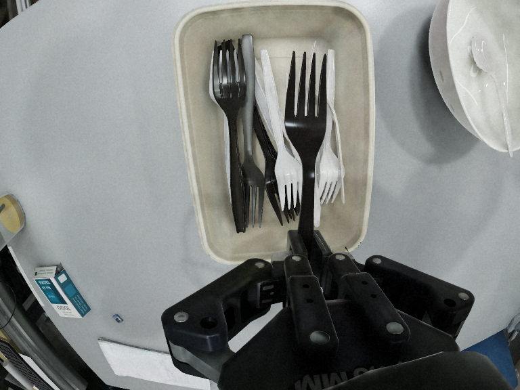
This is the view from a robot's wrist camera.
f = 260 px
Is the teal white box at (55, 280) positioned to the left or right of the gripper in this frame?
left
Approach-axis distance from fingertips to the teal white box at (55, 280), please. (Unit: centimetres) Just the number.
9.4
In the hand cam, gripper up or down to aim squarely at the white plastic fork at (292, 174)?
up
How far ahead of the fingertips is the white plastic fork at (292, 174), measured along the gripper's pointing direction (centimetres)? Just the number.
6.2
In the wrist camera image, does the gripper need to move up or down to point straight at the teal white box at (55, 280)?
down
